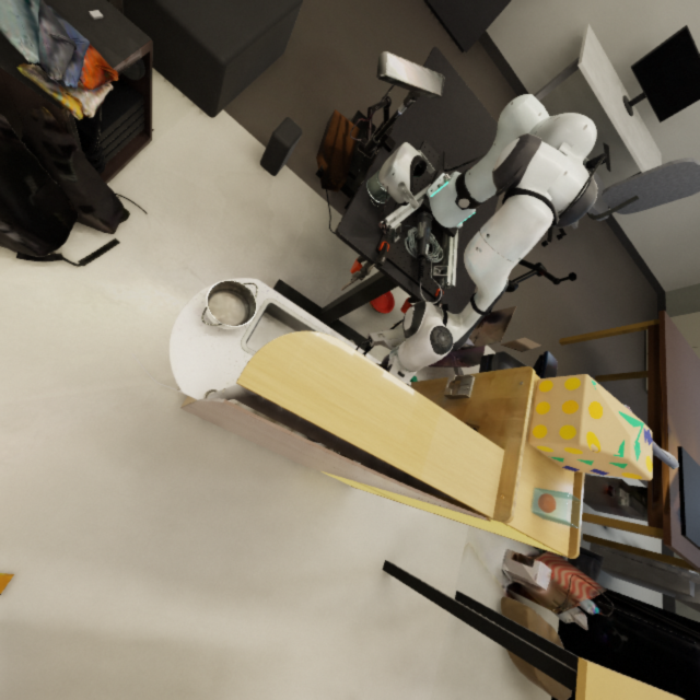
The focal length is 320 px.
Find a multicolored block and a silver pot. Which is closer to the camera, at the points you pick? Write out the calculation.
Multicolored block: pixel (564, 404), depth ≈ 75.6 cm
Silver pot: pixel (235, 305), depth ≈ 91.7 cm
Compare the depths: 75.6 < 91.7
Closer: multicolored block
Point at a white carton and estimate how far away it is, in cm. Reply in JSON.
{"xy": [527, 569], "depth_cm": 197.3}
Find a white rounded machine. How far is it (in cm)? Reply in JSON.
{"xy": [403, 158], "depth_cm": 96.1}
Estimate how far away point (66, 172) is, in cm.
101.1
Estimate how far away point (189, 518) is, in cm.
124.7
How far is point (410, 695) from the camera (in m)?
1.588
